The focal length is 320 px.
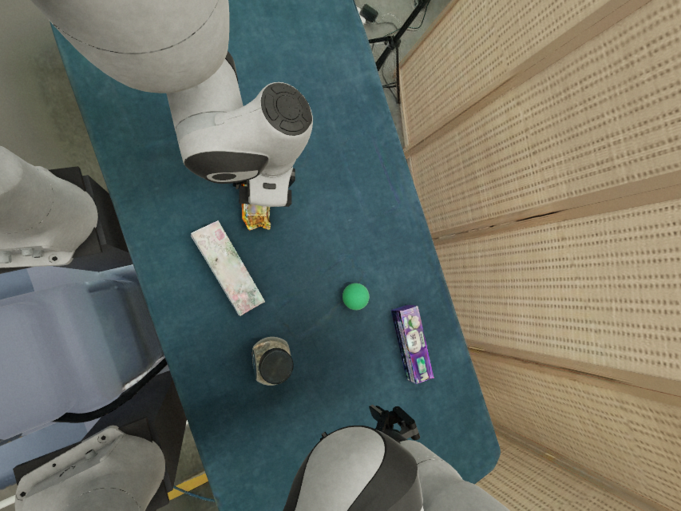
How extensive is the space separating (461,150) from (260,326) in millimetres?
1184

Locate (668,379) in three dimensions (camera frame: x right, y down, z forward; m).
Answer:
(0.775, 0.295, 0.780)

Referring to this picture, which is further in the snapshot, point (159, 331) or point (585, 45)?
point (585, 45)

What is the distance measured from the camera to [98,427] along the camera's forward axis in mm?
649

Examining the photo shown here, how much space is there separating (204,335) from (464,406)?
0.709 metres

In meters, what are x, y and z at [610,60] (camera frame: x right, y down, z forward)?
(0.741, -0.537, 0.902)

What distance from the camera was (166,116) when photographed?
66.4 centimetres

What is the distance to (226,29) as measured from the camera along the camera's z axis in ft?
0.699

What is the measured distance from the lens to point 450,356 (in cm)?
88.1

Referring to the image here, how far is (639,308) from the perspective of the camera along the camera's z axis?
0.845 metres

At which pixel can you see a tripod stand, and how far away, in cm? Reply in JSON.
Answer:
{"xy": [390, 43], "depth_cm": 129.2}

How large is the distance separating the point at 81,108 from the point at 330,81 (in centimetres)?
55.3

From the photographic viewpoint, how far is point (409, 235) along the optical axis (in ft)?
2.847

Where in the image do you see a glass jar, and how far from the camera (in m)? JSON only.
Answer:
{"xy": [275, 342], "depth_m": 0.642}

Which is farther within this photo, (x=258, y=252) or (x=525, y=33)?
(x=525, y=33)

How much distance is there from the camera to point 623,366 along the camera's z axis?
864 millimetres

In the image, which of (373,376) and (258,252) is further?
(373,376)

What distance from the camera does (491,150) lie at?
4.183ft

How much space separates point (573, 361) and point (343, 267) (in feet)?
2.527

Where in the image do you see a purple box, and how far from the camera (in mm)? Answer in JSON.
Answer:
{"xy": [413, 356], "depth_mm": 786}
